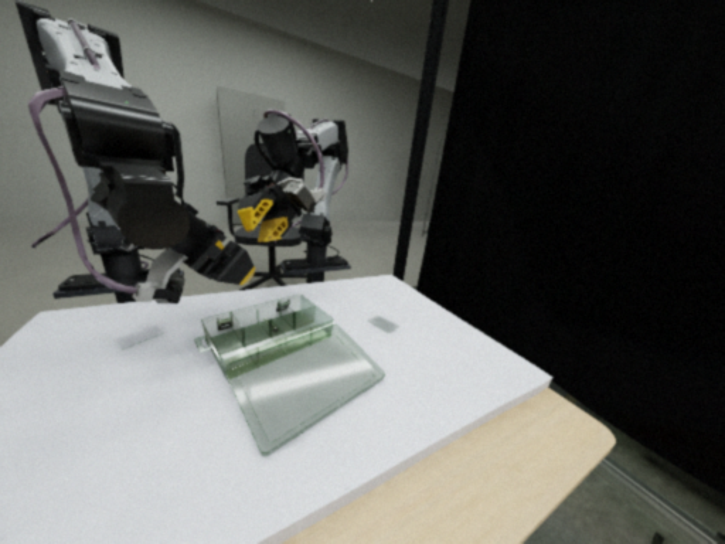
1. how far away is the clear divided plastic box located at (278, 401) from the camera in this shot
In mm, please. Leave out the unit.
326
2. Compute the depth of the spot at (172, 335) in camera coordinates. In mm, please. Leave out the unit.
447
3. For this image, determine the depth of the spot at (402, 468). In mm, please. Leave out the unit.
289
